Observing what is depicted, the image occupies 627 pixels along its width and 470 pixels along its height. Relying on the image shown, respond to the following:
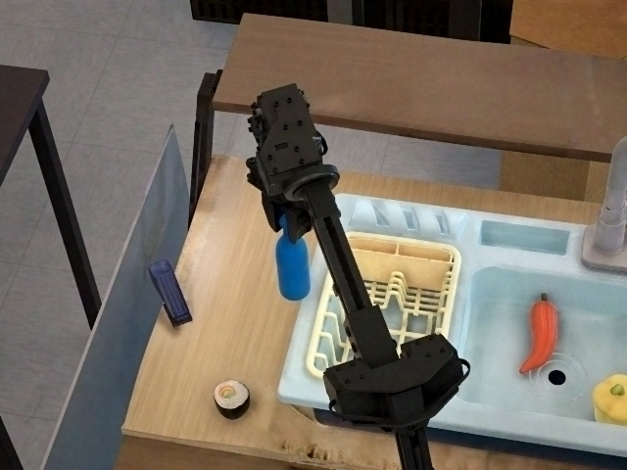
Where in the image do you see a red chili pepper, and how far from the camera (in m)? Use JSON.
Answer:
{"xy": [543, 307], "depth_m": 1.418}

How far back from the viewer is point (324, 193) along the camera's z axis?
1.141 meters

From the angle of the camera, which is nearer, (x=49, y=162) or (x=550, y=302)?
(x=550, y=302)

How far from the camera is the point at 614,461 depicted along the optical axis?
1.334m

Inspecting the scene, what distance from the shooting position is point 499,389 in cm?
139.3

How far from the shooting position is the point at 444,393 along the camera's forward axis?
107.6 centimetres

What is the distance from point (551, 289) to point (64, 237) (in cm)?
98.4

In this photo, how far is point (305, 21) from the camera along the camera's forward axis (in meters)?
1.668

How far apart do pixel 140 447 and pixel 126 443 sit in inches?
0.63

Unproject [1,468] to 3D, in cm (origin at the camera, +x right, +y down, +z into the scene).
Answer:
(-46.2, 34.6, 204.1)

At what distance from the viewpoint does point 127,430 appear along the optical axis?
4.642ft

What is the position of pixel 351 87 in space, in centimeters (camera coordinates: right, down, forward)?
(4.4, -17.0, 159.4)

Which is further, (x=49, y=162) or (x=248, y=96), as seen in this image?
(x=49, y=162)

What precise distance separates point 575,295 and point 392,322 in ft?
0.629

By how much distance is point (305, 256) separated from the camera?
4.360 ft

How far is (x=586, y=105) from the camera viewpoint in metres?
1.557

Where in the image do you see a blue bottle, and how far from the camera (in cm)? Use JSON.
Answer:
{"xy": [292, 268], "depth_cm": 133.1}

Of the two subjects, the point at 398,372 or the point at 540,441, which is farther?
the point at 540,441

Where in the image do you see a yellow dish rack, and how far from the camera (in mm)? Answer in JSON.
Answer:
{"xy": [399, 252], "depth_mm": 1440}

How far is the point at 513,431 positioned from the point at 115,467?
1.336ft
